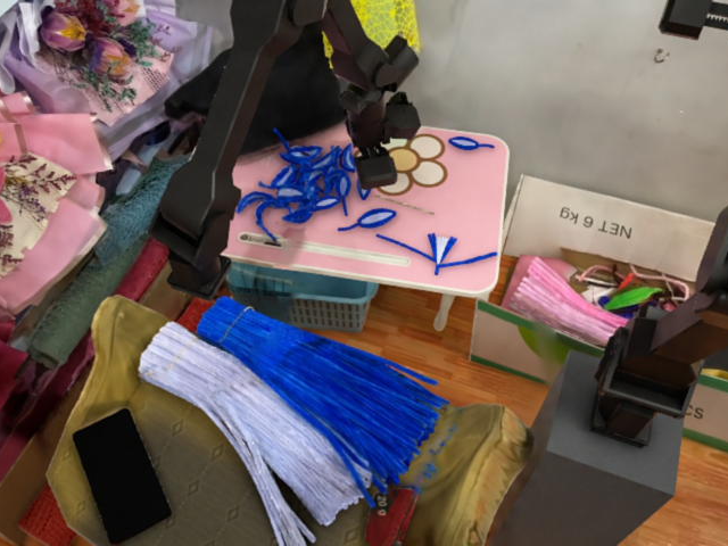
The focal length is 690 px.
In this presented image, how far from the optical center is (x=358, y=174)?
1.109m

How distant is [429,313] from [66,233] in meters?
0.728

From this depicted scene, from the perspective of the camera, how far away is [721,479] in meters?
1.256

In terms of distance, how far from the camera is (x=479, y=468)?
78.2cm

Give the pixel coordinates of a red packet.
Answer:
[383, 527]

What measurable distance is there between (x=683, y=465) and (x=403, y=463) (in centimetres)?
75.1

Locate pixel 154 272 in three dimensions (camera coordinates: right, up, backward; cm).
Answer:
(-38.6, 0.1, -126.4)

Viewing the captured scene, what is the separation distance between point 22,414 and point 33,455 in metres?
0.136

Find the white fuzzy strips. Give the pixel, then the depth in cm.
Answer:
[274, 431], 78.9 cm

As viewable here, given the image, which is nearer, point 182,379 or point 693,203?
point 182,379

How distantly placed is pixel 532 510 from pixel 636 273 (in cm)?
70.9

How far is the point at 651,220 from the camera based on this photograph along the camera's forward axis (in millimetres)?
1363

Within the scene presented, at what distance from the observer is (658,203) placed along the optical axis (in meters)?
1.353

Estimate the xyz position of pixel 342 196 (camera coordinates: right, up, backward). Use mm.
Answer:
(-38, 138, -1247)

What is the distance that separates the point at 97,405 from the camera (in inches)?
33.91

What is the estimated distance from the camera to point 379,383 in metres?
0.812

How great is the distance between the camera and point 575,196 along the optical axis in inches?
54.51

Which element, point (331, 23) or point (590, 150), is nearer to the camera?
point (331, 23)

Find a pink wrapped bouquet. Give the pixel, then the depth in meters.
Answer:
[17, 162], 1.066 meters
